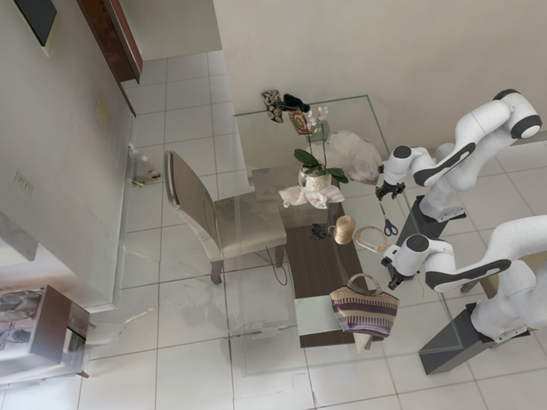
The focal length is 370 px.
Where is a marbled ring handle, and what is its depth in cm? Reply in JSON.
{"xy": [359, 238], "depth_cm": 189.2}
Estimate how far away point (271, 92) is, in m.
2.354
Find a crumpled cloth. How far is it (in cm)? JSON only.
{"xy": [296, 199], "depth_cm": 202.3}
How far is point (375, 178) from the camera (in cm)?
206.4
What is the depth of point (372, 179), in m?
2.062
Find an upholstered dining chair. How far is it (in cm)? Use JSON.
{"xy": [191, 196], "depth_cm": 209.1}
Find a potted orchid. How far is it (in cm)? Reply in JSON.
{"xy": [311, 169], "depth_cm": 189.9}
